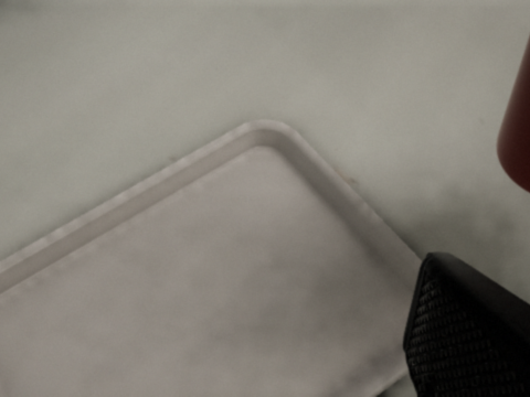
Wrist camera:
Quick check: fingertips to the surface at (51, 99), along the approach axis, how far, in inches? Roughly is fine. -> Close to 15 inches.
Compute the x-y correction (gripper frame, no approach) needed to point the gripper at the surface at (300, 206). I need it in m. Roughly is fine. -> The gripper should go 0.08 metres right and 0.12 metres down.
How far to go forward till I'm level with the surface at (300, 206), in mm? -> About 281 millimetres, forward only.
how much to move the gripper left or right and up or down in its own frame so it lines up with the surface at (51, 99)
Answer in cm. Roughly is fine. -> It's 10 centimetres left and 8 centimetres down.
